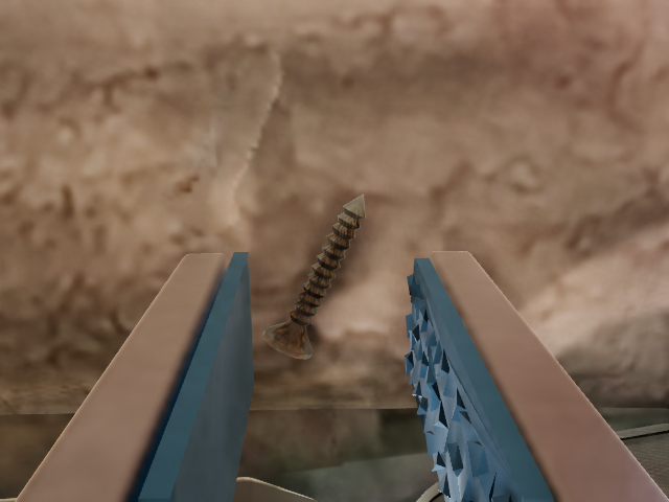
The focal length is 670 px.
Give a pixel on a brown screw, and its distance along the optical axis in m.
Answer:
(291,342), 0.107 m

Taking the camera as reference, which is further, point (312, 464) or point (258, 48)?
point (312, 464)

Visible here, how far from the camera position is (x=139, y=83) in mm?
103

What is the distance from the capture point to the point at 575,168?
10.2 cm

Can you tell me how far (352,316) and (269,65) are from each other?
4.2cm

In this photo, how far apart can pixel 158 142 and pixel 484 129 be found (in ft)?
0.166

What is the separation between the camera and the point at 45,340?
0.112 m

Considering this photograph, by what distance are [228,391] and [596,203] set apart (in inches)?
2.56

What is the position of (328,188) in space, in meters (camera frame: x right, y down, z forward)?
(-0.001, -0.010, 0.106)

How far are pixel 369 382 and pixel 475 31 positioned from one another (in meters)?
0.059

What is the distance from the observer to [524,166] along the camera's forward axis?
10.3 centimetres

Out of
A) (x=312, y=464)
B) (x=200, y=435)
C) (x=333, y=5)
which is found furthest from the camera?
(x=312, y=464)

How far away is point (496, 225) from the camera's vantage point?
0.106 meters

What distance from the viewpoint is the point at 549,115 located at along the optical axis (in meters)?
0.100

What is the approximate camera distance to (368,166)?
105mm

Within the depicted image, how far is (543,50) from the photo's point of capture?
3.80 inches

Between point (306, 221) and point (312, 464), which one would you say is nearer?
point (306, 221)

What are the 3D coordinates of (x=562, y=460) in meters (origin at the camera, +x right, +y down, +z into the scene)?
(0.016, 0.015, 0.047)
